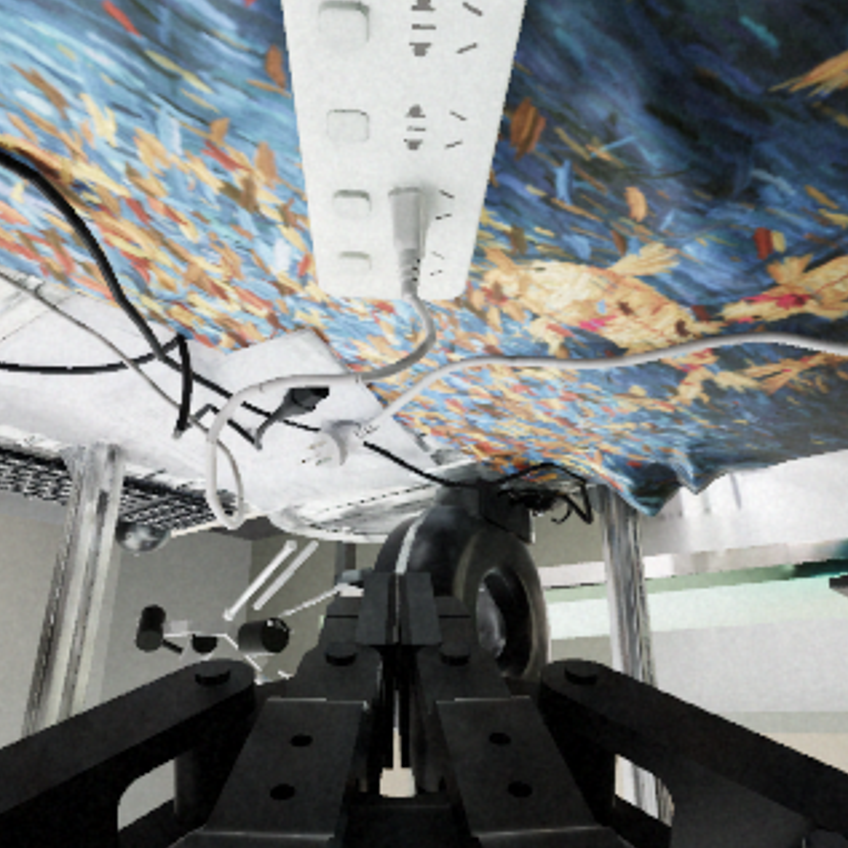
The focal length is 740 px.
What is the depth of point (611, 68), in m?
0.273
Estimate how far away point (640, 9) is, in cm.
25.2
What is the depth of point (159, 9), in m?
0.248
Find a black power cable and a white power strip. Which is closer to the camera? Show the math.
Black power cable: at (185, 367), depth ≈ 44.2 cm
White power strip: at (399, 14), depth ≈ 22.3 cm
Compare the depths: 22.3 < 44.2
Closer: white power strip
